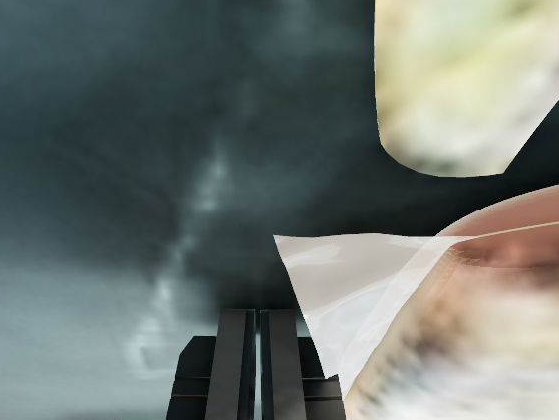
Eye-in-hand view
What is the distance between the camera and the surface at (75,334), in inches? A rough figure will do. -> approx. 5 inches
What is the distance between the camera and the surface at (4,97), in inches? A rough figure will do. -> approx. 3 inches
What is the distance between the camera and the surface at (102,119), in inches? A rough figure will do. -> approx. 3 inches
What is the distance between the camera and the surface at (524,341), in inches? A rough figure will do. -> approx. 3 inches
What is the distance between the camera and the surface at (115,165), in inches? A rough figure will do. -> approx. 3 inches
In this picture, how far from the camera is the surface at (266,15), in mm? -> approx. 63 millimetres
